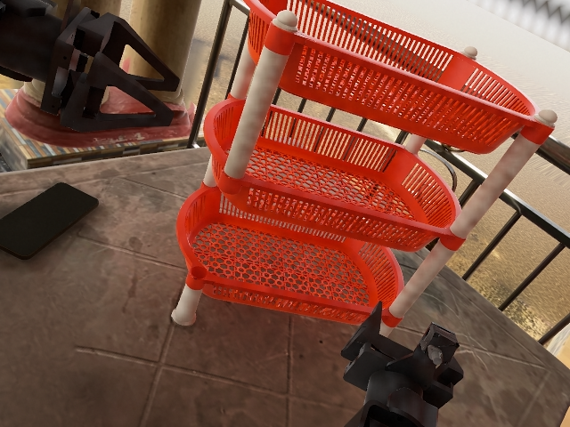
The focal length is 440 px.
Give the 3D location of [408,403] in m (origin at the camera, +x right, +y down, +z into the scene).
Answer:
(0.119, 0.183, 0.427)

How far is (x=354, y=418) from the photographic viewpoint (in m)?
0.432

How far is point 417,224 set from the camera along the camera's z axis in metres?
0.524

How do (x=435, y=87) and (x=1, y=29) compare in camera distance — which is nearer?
(x=1, y=29)

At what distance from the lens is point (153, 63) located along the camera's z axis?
0.442m

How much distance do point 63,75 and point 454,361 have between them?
0.486 m

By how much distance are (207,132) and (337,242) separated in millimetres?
368

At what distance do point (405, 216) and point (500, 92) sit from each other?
0.677ft

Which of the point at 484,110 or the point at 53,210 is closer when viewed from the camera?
the point at 484,110

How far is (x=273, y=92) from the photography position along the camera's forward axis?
0.411m

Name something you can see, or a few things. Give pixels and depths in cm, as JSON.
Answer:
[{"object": "metal railing", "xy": [546, 224], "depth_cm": 105.1}, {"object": "black smartphone", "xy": [44, 220], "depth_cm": 64.5}]

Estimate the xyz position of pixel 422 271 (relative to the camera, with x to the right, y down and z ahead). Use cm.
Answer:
(17.9, 7.6, 57.7)

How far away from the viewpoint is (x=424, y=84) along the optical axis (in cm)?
41.1

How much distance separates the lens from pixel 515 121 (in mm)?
442

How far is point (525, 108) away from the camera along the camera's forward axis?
51.3 cm

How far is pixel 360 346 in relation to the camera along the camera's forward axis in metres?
0.495

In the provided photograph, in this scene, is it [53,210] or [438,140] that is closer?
[438,140]

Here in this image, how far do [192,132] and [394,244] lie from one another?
1483mm
